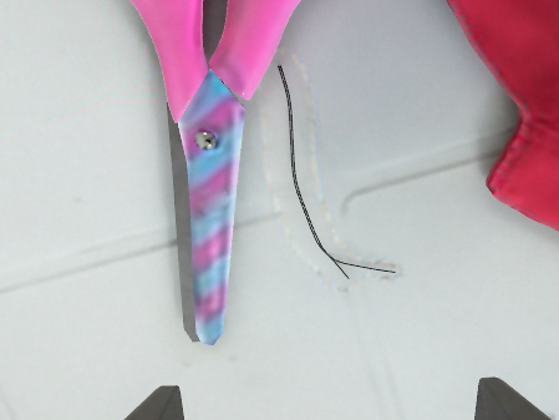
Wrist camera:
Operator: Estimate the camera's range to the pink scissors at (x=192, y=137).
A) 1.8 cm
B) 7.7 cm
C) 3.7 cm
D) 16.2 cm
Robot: D
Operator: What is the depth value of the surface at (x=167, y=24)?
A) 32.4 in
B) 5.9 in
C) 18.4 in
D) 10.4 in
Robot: B
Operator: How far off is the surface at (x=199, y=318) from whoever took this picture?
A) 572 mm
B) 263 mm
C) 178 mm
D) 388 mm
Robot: C
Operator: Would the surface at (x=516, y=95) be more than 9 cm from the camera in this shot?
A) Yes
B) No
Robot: A
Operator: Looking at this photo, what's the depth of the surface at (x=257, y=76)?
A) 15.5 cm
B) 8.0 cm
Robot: A
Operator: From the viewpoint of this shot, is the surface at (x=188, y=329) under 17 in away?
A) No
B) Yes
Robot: B
